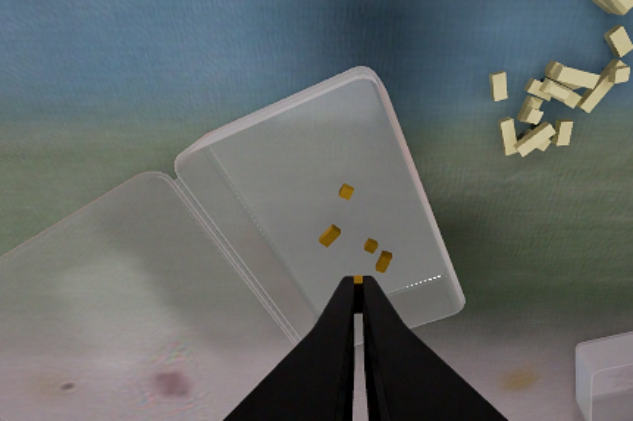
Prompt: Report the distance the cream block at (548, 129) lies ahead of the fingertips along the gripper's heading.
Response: 2.6 centimeters

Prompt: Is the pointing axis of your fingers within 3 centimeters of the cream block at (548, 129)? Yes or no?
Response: No

